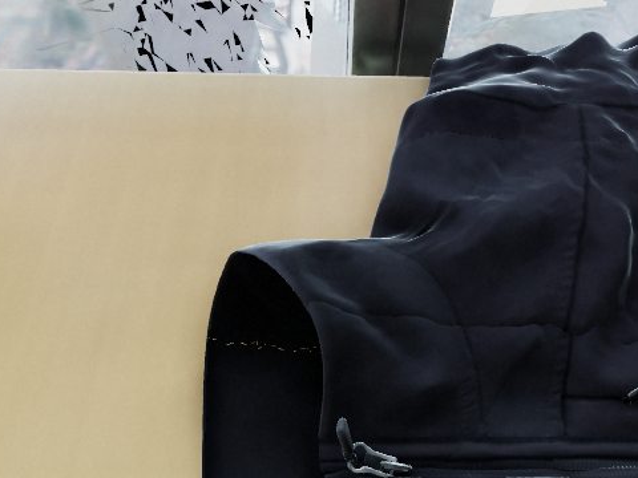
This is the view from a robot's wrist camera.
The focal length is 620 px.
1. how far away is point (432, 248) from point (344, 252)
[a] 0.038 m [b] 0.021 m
[a]
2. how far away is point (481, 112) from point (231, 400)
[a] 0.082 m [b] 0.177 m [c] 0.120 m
[b]
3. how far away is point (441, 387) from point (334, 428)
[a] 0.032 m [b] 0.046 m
[b]
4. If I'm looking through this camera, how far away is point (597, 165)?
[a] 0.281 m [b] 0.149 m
[a]
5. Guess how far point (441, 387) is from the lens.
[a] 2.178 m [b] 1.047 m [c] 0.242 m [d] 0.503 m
[c]
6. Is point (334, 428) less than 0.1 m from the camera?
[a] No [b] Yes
[a]
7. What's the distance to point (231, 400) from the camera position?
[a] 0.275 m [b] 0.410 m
[a]
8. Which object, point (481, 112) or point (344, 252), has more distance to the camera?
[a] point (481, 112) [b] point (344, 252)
[a]
